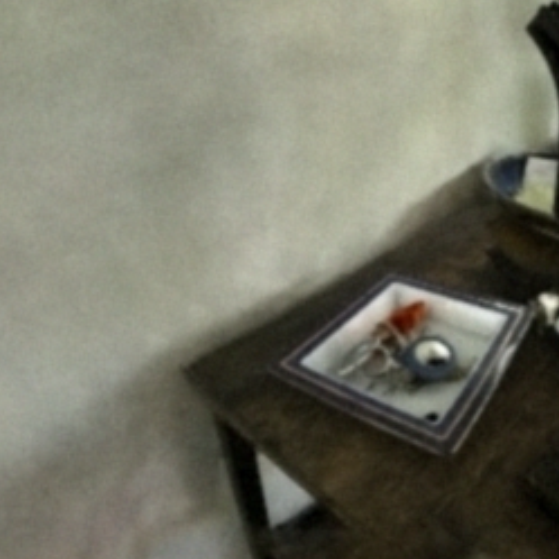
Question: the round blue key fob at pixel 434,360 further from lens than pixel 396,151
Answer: no

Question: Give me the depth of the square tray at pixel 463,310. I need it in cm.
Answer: 35.7

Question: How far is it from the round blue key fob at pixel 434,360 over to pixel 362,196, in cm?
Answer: 19.5

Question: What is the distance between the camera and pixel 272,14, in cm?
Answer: 30.9

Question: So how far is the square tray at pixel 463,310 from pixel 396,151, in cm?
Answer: 19.2

